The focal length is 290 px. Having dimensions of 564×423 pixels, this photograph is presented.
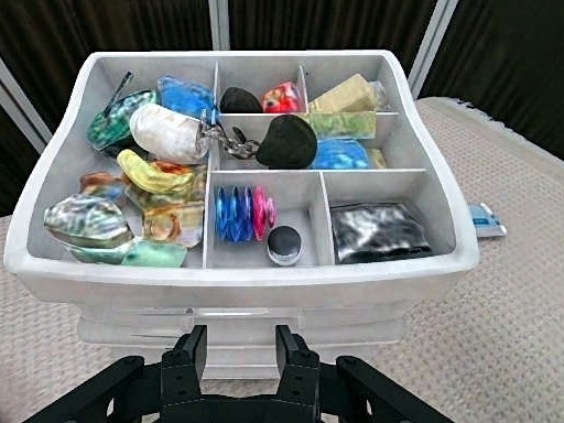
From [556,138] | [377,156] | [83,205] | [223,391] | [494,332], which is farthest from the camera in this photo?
[556,138]

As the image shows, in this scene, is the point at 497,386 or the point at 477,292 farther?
the point at 477,292

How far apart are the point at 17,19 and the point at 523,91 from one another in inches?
41.20

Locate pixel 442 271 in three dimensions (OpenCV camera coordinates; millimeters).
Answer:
(68, 24, 140)

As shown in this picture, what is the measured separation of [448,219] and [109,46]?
72.3 cm

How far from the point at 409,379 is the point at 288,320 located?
186 mm

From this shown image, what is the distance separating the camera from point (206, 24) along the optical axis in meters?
0.676

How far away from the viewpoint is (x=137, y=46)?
0.594m

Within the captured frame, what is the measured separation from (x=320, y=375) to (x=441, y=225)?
9.1 centimetres

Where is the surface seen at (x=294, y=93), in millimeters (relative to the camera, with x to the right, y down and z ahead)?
(6, -83, 191)

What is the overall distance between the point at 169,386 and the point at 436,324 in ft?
1.070

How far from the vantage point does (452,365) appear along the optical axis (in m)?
0.327

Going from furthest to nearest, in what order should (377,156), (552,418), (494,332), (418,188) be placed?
(494,332)
(552,418)
(377,156)
(418,188)

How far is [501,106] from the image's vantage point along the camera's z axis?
72.6 centimetres

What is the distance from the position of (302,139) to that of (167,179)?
0.073 metres

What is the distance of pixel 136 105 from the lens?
16.3cm

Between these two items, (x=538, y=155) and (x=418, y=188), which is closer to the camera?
(x=418, y=188)

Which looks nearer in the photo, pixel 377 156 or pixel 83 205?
pixel 83 205

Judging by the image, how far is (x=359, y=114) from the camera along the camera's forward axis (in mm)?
179

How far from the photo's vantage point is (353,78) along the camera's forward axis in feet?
0.603

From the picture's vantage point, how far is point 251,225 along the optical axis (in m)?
0.139

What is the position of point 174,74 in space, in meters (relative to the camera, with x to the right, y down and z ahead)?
(-0.079, -0.100, 0.186)

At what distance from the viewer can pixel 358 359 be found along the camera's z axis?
137 mm
